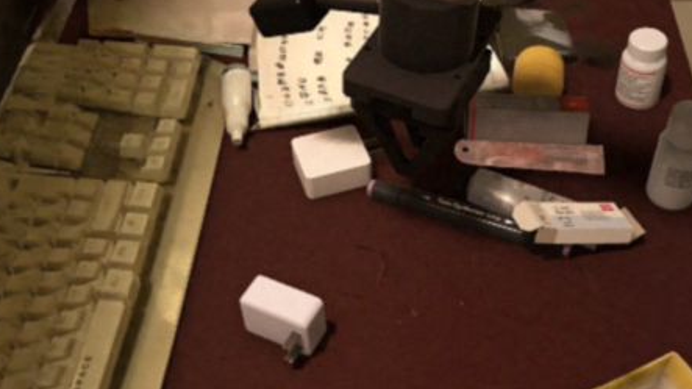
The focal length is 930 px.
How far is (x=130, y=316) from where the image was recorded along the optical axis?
0.58 m

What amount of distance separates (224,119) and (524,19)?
0.27 meters

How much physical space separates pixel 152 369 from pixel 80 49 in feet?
0.98

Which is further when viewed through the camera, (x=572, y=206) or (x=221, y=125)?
(x=221, y=125)

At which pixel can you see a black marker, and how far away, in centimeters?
[411,196], 64.8 centimeters

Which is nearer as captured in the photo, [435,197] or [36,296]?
[36,296]

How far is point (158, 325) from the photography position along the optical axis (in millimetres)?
587

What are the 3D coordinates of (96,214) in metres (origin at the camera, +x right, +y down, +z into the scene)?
(-0.165, 0.013, 0.626)

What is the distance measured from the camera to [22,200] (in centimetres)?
63.3

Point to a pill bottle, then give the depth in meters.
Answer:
[681, 141], 0.603 meters

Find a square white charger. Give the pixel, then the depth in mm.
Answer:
(317, 161), 664 mm

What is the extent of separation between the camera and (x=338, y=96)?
0.73m

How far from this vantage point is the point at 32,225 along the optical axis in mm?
627

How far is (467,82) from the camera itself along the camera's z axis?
0.54 metres

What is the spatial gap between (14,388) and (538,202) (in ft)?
1.16

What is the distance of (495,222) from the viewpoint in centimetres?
62.7

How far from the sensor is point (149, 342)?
22.71 inches

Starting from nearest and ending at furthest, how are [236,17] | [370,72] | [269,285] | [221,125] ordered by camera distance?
[370,72] → [269,285] → [221,125] → [236,17]

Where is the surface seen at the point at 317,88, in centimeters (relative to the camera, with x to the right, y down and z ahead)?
(-2.2, -8.5, 74.6)

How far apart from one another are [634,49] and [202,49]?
1.113ft
